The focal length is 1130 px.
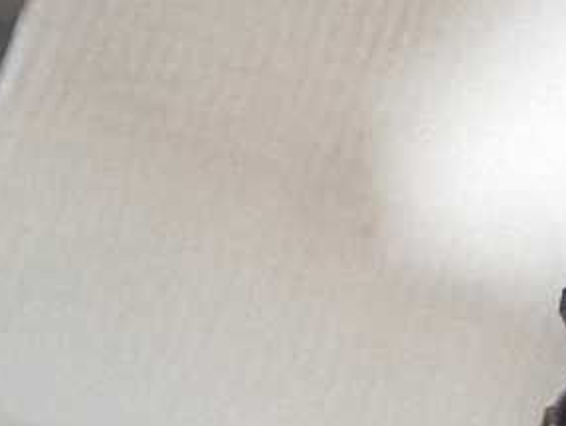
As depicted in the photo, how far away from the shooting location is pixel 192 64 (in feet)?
0.449

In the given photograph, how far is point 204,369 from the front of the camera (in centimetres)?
13.1

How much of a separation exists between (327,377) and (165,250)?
2.4 centimetres

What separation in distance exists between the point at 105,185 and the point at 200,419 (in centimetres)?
3.0

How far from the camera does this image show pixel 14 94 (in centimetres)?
13.4

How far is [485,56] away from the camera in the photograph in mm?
141

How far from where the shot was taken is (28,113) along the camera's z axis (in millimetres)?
134

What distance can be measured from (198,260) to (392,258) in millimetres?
23

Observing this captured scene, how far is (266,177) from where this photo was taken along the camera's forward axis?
13.6cm

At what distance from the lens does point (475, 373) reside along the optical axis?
0.135 meters

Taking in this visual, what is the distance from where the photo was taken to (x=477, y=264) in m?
0.137

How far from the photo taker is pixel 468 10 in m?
0.141

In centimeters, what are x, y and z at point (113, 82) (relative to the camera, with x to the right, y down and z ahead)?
(-2.0, -1.6, 13.5)

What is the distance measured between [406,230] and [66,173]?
0.134 feet

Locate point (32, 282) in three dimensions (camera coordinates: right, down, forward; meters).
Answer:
(-0.029, 0.008, 0.131)

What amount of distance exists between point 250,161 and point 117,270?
0.067ft

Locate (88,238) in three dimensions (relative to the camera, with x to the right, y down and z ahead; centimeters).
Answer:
(-2.3, 0.3, 13.2)

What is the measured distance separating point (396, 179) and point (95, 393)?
44 millimetres
